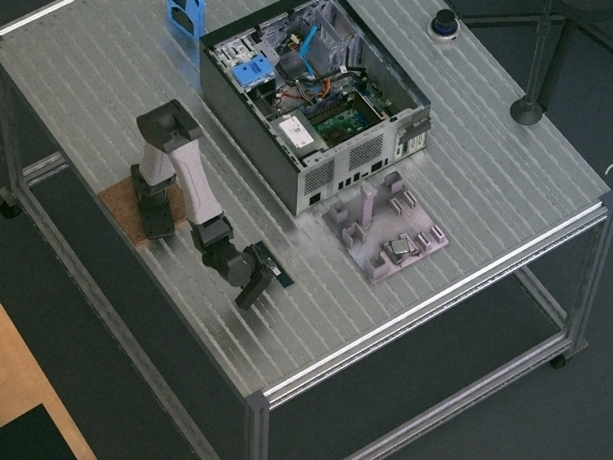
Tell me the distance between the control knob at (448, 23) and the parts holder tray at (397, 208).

1.8 ft.

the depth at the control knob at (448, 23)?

16.0 ft.

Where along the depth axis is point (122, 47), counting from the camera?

15.9 ft.

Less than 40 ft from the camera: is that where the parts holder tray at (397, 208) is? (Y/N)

Y.

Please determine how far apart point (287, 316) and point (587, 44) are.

5.9 ft.

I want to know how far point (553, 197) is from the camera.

15.3 ft.

